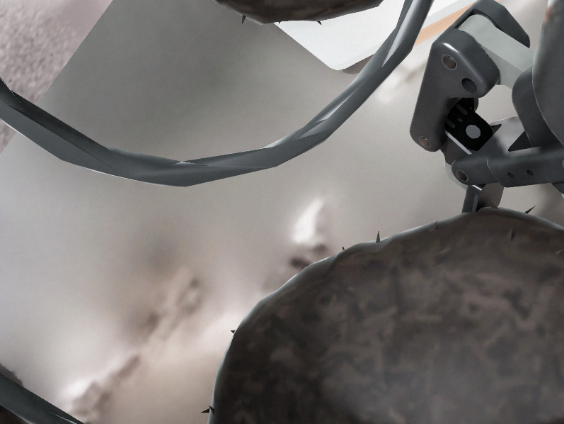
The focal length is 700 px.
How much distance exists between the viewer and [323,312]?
0.293m

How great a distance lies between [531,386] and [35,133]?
0.200m

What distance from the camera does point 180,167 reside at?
0.131 m

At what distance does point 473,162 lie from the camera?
0.837ft

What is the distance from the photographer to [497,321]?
260 mm

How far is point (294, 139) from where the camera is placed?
0.441ft

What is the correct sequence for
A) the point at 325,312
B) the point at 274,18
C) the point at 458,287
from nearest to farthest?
the point at 458,287 → the point at 325,312 → the point at 274,18

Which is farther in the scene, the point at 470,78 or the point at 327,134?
the point at 470,78

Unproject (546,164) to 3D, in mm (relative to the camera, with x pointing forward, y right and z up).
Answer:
(220, 84, 15)

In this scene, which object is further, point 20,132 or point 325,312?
point 325,312

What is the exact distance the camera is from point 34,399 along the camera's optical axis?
17.6cm

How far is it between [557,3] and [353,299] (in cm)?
15.4

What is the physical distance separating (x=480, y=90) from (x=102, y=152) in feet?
0.460

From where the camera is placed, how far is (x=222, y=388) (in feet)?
0.995

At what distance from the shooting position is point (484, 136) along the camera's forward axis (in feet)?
0.870

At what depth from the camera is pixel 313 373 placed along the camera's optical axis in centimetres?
28.4

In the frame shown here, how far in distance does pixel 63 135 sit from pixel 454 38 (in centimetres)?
14.3

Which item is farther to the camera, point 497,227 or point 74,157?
point 497,227

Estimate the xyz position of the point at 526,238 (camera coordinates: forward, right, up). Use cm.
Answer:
(26.7, 9.4, -1.0)

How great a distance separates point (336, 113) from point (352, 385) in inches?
6.60

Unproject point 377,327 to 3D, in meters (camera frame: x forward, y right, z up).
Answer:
(0.280, 0.038, -0.046)

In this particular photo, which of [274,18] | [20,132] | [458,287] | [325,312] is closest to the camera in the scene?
[20,132]
